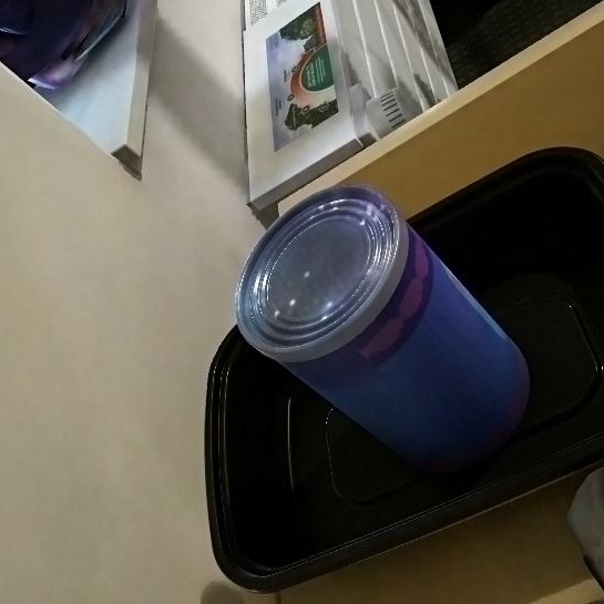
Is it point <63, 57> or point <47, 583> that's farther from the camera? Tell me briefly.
I'd go with point <63, 57>.
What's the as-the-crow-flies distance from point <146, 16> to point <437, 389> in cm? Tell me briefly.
approx 57.5 centimetres
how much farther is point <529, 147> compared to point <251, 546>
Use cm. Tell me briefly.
It's 25.6 centimetres deeper.
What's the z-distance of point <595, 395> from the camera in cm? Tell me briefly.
Approximately 34.2 centimetres.
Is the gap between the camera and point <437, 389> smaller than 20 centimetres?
nope
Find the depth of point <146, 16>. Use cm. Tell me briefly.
It's roughly 76.8 centimetres from the lens.
